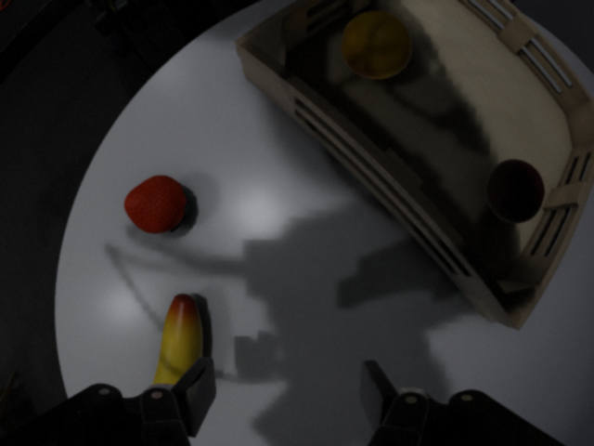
1. i need the depth for the yellow round fruit seen at (x=364, y=41)
In centimeters, please. Format: JSON
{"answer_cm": 17.1}
2. Has the plum seen at (x=510, y=196) got more than 40 cm of space between it and the camera? Format: JSON
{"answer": false}
3. distance from camera to point (x=28, y=212), in centimeters? Format: JSON
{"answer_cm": 98.1}
4. Going by depth from the camera, is the red orange small fruit seen at (x=153, y=198) the nearer one relative to point (x=27, y=269)? Format: JSON
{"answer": true}
5. Give me the depth of point (x=109, y=226). In centimeters, please. Format: JSON
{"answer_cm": 21.5}
6. What's the z-distance of point (x=445, y=440) from the camera, in centimeters? Format: JSON
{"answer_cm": 6.2}
